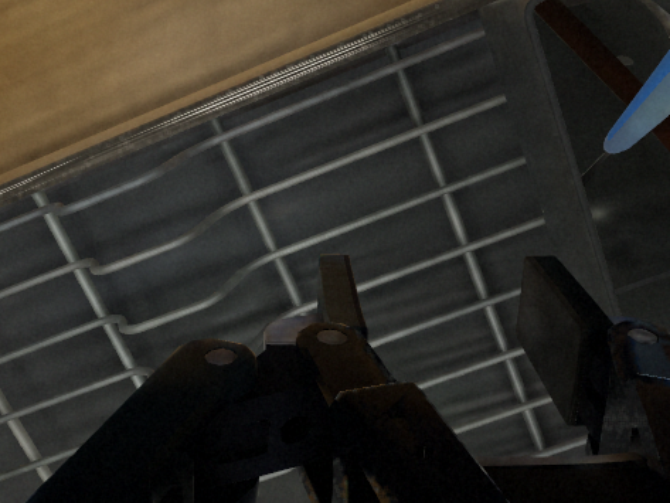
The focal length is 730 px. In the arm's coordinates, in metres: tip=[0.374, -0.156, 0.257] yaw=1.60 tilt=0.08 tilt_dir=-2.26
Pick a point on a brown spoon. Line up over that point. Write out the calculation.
Brown spoon: at (565, 30)
Where the gripper would land: (382, 144)
Offset right in the image ≈ 0.064 m
Offset up in the image ≈ 0.054 m
Image right, in the arm's axes = (cos(yaw), sin(yaw)) = (cos(1.60), sin(1.60)) = (-0.029, 1.000)
Image up, in the arm's axes = (-sin(yaw), cos(yaw)) = (-1.000, -0.029)
Move = offset right · image right + offset up · image up = 0.064 · (-0.029, 1.000) + 0.054 · (-1.000, -0.029) = (-0.056, 0.062) m
New position = tip + move = (0.374, -0.156) + (-0.056, 0.062) = (0.318, -0.094) m
Distance to move = √((-0.056)² + 0.062²) = 0.084 m
Lined up to begin with (within 0.02 m)? 0.084 ≥ 0.02, so no
